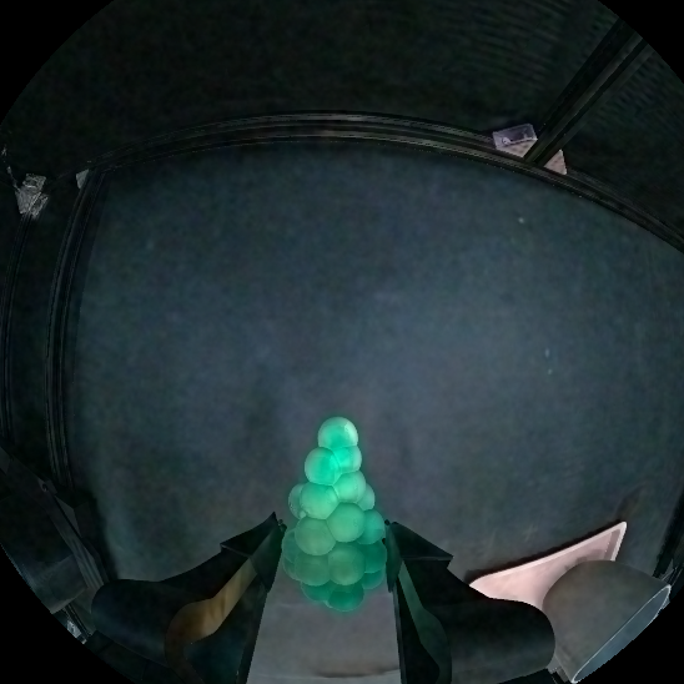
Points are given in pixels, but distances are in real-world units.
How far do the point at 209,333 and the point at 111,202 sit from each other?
183 mm

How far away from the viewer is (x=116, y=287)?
0.186m

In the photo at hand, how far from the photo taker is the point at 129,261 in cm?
18.8

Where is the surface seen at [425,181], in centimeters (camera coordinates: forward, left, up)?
(18.6, -6.2, 12.2)

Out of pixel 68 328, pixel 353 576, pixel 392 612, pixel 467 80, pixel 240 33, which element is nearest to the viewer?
pixel 353 576

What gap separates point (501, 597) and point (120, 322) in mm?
419

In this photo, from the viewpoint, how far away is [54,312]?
17.1cm

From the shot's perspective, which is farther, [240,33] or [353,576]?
[240,33]

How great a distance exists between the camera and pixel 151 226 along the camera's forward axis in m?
0.189

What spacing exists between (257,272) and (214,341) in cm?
5.6

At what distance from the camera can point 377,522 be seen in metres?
0.085

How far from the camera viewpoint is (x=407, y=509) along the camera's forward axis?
0.172 meters

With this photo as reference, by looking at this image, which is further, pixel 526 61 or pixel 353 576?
pixel 526 61

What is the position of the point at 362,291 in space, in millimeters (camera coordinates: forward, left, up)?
(182, -13, 33)

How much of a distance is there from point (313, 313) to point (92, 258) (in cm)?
21.9

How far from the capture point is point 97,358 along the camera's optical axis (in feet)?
0.599

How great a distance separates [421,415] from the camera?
17.6 cm
